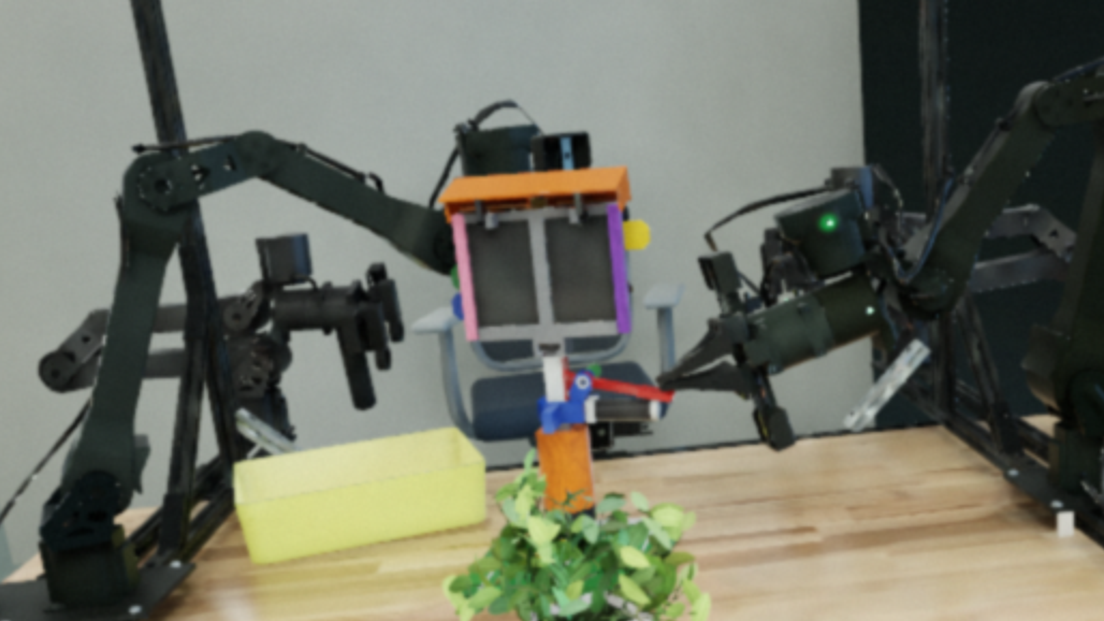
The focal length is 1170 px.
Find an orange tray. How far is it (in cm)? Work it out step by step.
Position in the image: (484, 192)
Endpoints: (438, 201), (628, 188)
Size in the image = √((628 - 438)² + (201 - 188)²) = 190 px
True size ≈ 15.9 cm
Depth = focal length × true size / size in the image = 1170 × 15.9 / 190 = 97.9 cm
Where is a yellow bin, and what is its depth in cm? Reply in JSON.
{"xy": [404, 469], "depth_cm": 135.6}
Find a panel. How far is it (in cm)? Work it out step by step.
Position in the image: (507, 261)
Endpoints: (459, 277), (532, 268)
Size in the image = √((532 - 459)² + (277 - 268)²) = 74 px
True size ≈ 6.3 cm
Depth = focal length × true size / size in the image = 1170 × 6.3 / 74 = 99.6 cm
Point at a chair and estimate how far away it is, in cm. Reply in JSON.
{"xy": [507, 413], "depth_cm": 294.5}
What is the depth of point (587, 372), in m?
1.04
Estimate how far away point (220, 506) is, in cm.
130.5
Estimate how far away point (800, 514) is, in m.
1.17
